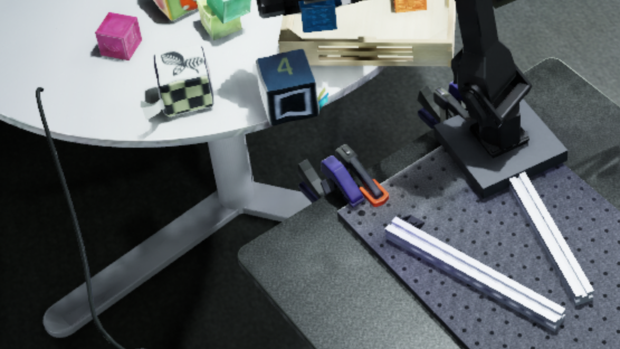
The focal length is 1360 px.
**Question:** is the patterned cube at x=277, y=88 thinner than 4 centimetres across
True or false?
**Answer:** false

